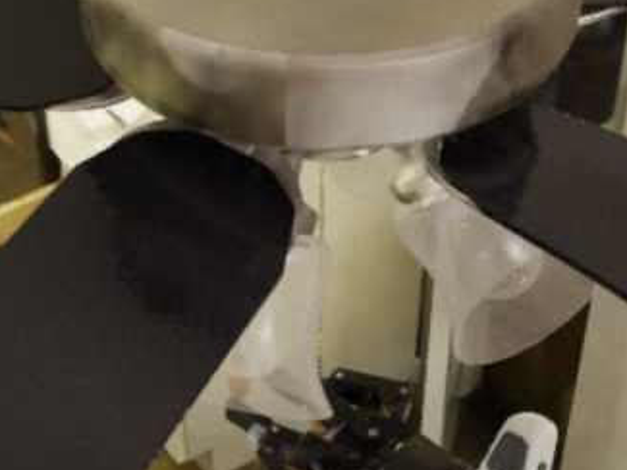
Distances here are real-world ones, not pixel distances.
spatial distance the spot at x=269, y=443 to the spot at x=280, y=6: 15 in
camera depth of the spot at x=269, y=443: 43 in
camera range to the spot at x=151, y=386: 30 in
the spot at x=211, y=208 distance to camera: 34 in
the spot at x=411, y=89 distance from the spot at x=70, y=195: 7 in
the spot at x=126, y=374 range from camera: 30 in
